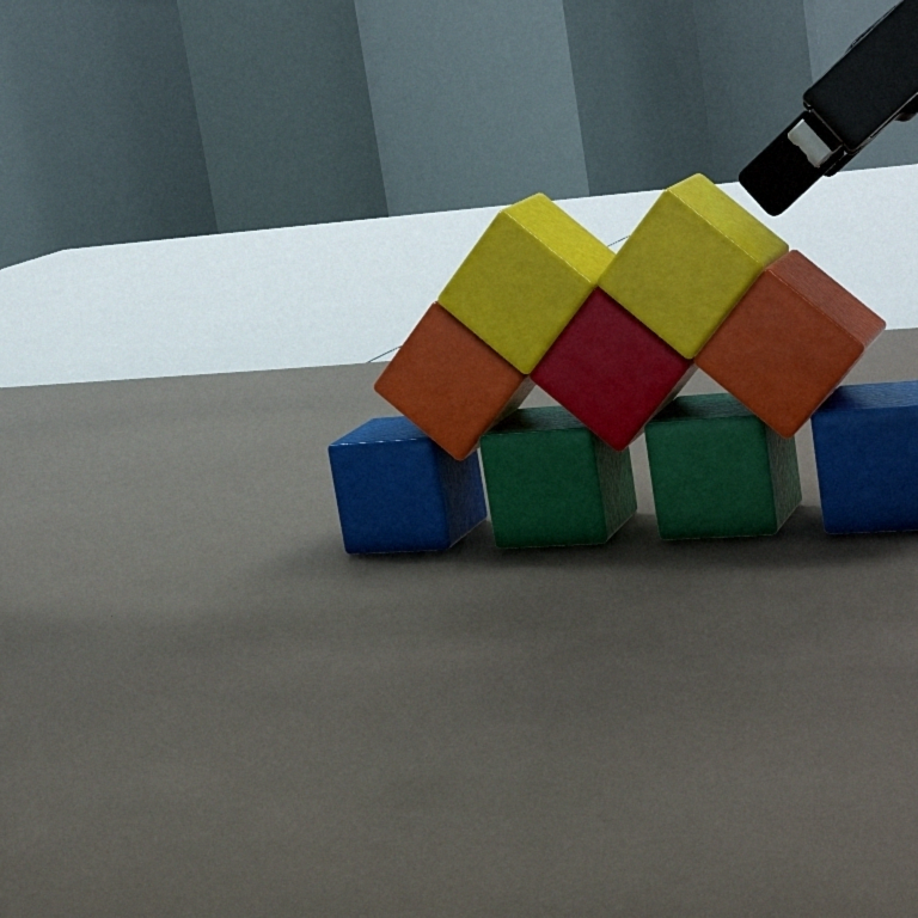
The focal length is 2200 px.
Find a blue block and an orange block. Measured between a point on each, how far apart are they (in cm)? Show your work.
Blue block: pixel (433, 502), depth: about 91.5 cm
Orange block: pixel (764, 348), depth: about 84.3 cm
Offset in the image plane: about 14.2 cm
Depth offset = 91.5 - 84.3 = 7.2 cm
Straight-line distance = sqrt(offset in the image plane^2 + depth offset^2) = sqrt(14.2^2 + 7.2^2) = 15.9 cm
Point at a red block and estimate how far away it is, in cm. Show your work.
Location: (600, 387)
Opposite edges: (577, 419), (647, 326)
Apparent span = sqrt((647 - 577)^2 + (419 - 326)^2) = 116 px
True span: about 4.9 cm
Depth = focal length * true span / apparent span = 2200 * 4.9 / 116 = 92.9 cm
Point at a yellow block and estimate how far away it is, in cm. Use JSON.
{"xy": [687, 254], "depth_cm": 84.6}
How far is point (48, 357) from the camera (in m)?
1.649
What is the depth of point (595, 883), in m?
0.572
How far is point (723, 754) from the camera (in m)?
0.646
